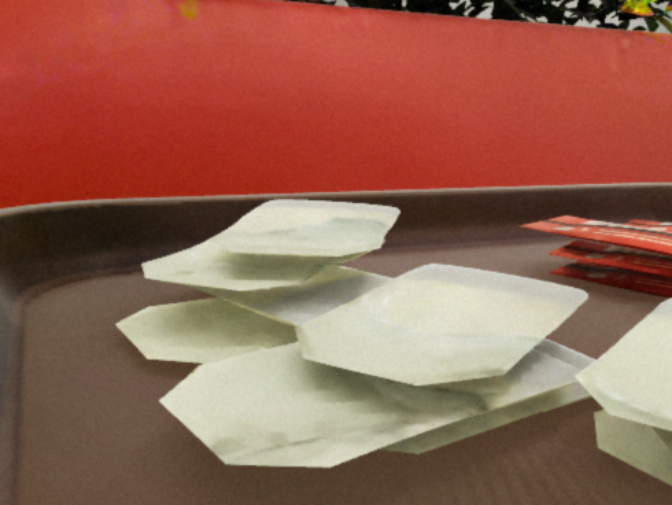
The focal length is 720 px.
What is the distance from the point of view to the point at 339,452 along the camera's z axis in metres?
0.092

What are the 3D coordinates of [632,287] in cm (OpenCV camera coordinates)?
(8.1, 1.0, 19.1)

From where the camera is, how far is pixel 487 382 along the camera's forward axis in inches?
4.32

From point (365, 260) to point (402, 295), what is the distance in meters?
0.096

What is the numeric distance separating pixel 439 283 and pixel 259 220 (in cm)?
5.2

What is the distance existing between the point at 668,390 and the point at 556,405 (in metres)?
0.027

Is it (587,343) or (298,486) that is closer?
(298,486)

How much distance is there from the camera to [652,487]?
10.1 cm

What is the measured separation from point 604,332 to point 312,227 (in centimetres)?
7.3

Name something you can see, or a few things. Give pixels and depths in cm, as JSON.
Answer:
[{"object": "tea bag", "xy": [295, 217], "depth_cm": 17.4}]

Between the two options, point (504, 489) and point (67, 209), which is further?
point (67, 209)

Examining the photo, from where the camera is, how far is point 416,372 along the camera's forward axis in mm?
100

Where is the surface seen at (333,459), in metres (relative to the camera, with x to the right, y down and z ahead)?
(0.000, 0.025, 0.090)

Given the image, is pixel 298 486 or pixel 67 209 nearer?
pixel 298 486

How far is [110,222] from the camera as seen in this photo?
21.4cm

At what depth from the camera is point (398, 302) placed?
0.131m

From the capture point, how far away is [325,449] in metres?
0.092

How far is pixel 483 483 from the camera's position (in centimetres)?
10.2
